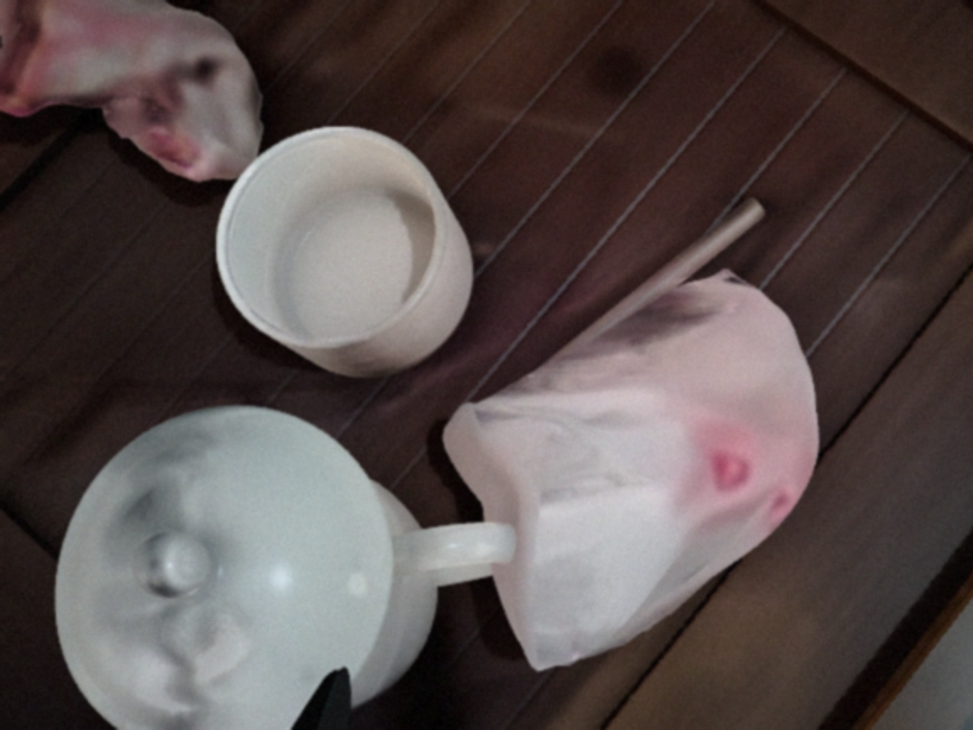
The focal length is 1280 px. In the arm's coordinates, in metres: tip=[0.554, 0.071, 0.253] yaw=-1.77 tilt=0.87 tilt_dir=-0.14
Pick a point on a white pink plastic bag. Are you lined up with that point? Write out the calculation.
White pink plastic bag: pixel (668, 507)
Spot straight below the gripper: (719, 657)
Error right in the image ≈ -0.013 m
Error up in the image ≈ 0.041 m
Image right, in the arm's axes = (cos(yaw), sin(yaw)) = (cos(-1.77), sin(-1.77)) = (-0.198, -0.980)
Image up, in the arm's axes = (-sin(yaw), cos(yaw)) = (0.980, -0.198)
Move = error right * image right + error up * image up = -0.013 * (-0.198, -0.980) + 0.041 * (0.980, -0.198) = (0.043, 0.005) m
New position = tip + move = (0.554, 0.071) + (0.043, 0.005) = (0.597, 0.076) m
Distance to move = sqrt(0.043^2 + 0.005^2) = 0.043 m
Lined up (within 0.02 m)? 0.043 >= 0.02, so no
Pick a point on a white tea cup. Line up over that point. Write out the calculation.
White tea cup: pixel (291, 254)
Spot straight below the gripper: (719, 657)
Error right in the image ≈ -0.156 m
Error up in the image ≈ 0.144 m
Image right, in the arm's axes = (cos(yaw), sin(yaw)) = (cos(-1.77), sin(-1.77)) = (-0.198, -0.980)
Image up, in the arm's axes = (-sin(yaw), cos(yaw)) = (0.980, -0.198)
Move = error right * image right + error up * image up = -0.156 * (-0.198, -0.980) + 0.144 * (0.980, -0.198) = (0.172, 0.124) m
New position = tip + move = (0.554, 0.071) + (0.172, 0.124) = (0.726, 0.195) m
Distance to move = sqrt(0.172^2 + 0.124^2) = 0.212 m
Lined up to begin with (within 0.02 m)? 0.212 >= 0.02, so no
